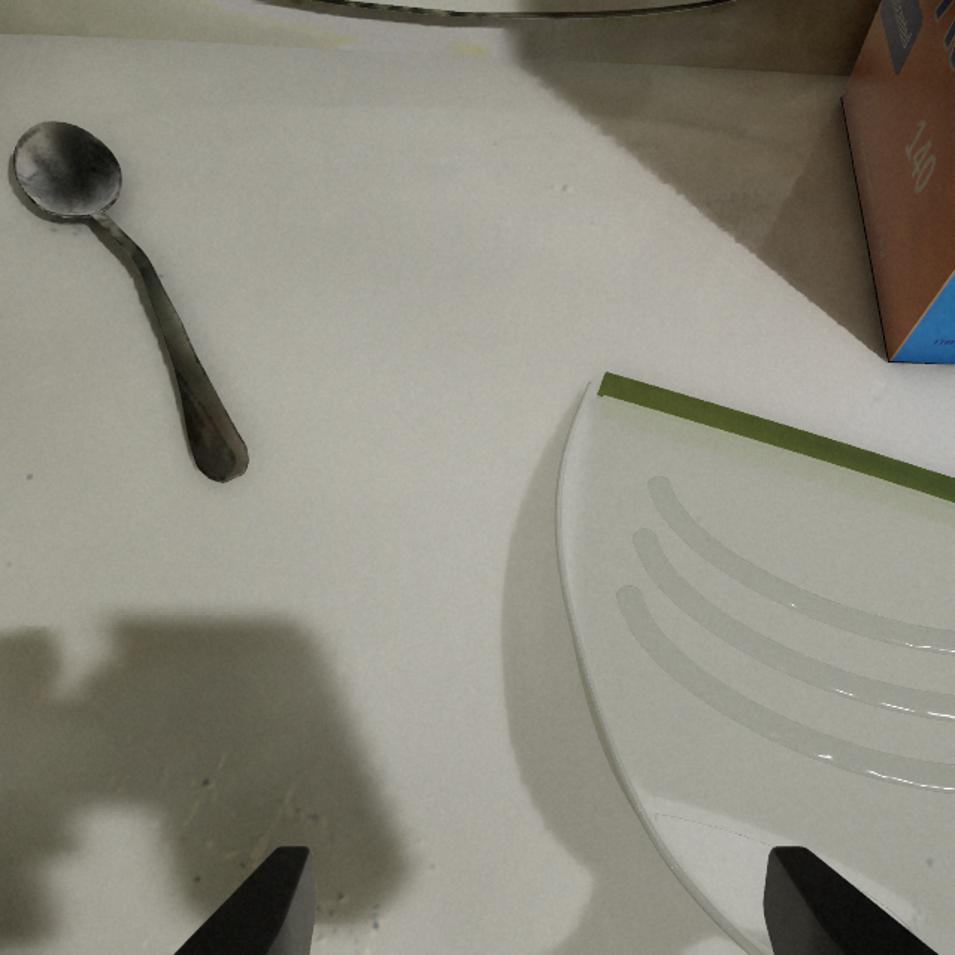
In the wrist view, how should the gripper be shifted to sit in line with the metal spoon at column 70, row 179? Use a full sentence.
Answer: Lining up the fingers on the metal spoon means moving them 175 millimeters to the left and 93 millimeters up.
How big a vertical shift, in the gripper's own frame, aims the gripper at the surface at column 711, row 93? Use a full sentence.
Answer: In the gripper's frame, the surface at column 711, row 93's up/down displacement from the approach line is 135 millimeters up.
Question for the scene: gripper goes 200 millimeters ahead in its facing direction — is the metal spoon still beyond it?
Answer: Yes
Current distance from fingertips to the surface at column 499, row 164? Use a full sentence.
Answer: The gap from the gripper tips to the surface at column 499, row 164 is around 327 millimeters.
What's the remaining forward stroke to the surface at column 711, row 93? Use a full sentence.
Answer: The forward offset of the surface at column 711, row 93 from the gripper's fingertips along the gripper's pointing direction is 357 millimeters.
The surface at column 779, row 245: still ahead of the fingertips after they advance 200 millimeters in the direction they face?
Answer: Yes
Tell me the sideways offset of the surface at column 779, row 245 relative to the end effector. Use a full sentence.
Answer: The left/right displacement of the surface at column 779, row 245 relative to the tool tip is 119 millimeters to the right.
How much left-right adjustment before the fingers are lined up with the surface at column 711, row 93? Use a full sentence.
Answer: The lateral offset of the surface at column 711, row 93 from the gripper fingertips is 104 millimeters to the right.
